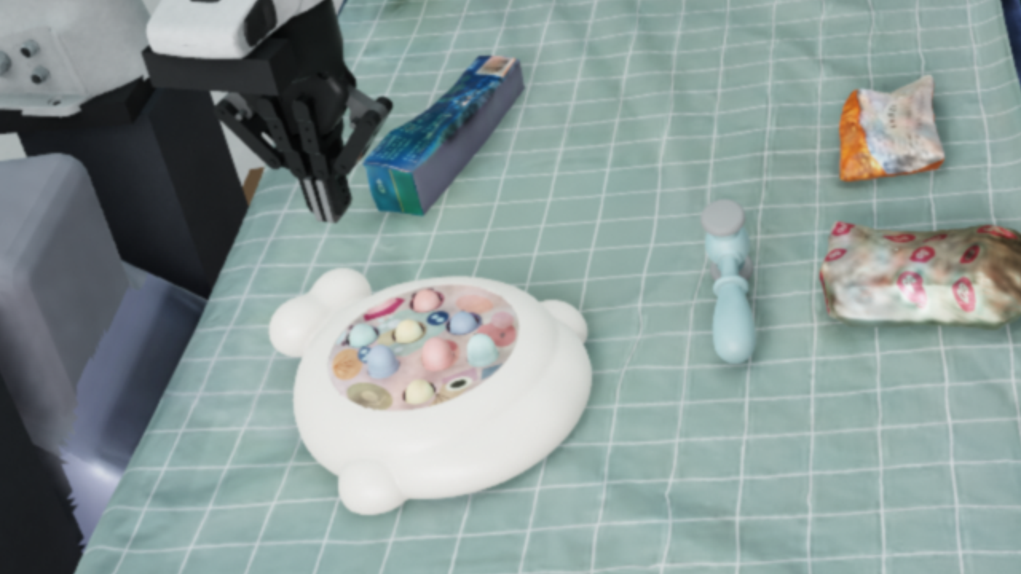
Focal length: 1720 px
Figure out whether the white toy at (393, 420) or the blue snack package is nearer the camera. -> The white toy
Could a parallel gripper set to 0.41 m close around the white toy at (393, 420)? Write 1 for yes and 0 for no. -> 1
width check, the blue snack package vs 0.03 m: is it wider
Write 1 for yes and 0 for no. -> 1
